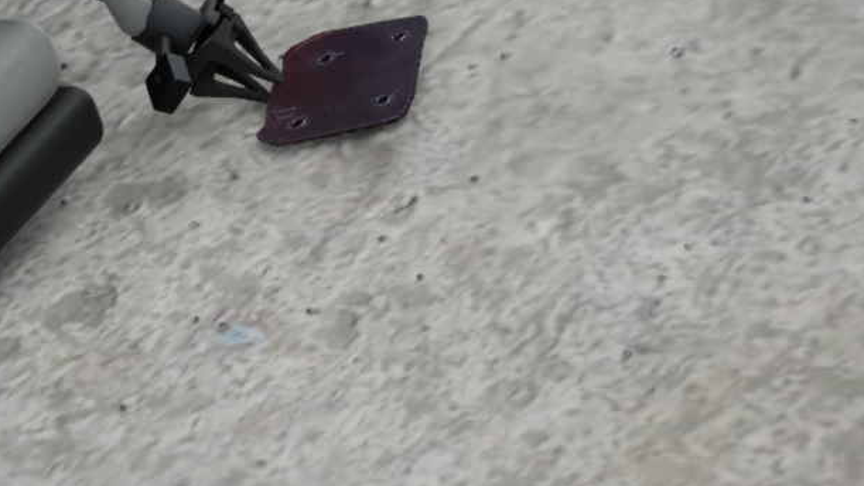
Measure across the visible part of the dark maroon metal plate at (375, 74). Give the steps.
True size ≈ 15.1 cm
Edge pixels: (270, 96), (419, 65)
Apparent size = sqrt((419 - 270)^2 + (96 - 65)^2) = 152 px
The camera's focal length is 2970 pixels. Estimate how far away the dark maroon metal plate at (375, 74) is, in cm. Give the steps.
Depth = focal length * true size / apparent size = 2970 * 15.1 / 152 = 295.0 cm
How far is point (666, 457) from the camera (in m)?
2.229
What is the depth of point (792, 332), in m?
2.315
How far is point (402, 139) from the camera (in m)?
2.753
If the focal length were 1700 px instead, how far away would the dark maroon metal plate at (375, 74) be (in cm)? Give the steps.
Depth = focal length * true size / apparent size = 1700 * 15.1 / 152 = 168.9 cm
